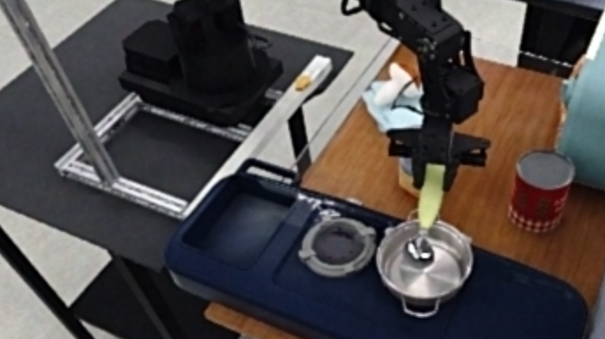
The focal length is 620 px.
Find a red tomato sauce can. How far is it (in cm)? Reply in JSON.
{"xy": [533, 195], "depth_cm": 72.2}
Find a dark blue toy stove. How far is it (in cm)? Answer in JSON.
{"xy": [261, 269], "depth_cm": 69.7}
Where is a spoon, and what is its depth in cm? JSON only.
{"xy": [430, 206], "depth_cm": 62.6}
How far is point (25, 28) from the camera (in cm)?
67.5
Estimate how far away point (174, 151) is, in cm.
94.2
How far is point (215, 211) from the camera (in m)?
0.78
